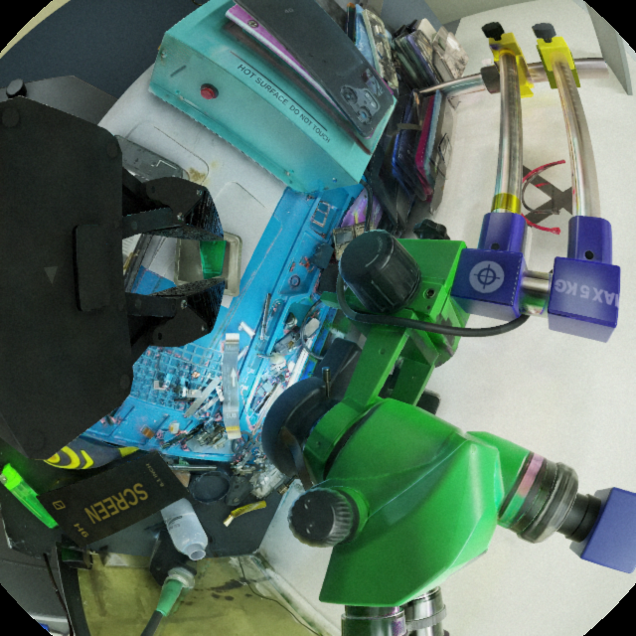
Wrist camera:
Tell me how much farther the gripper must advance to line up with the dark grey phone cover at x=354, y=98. 0.027 m.
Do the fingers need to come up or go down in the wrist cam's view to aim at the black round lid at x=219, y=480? Down.
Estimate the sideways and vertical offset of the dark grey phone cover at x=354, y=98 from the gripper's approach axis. 0.099 m to the right, 0.135 m up.
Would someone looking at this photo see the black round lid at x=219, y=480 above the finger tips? No.
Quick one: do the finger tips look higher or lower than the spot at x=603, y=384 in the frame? Higher.
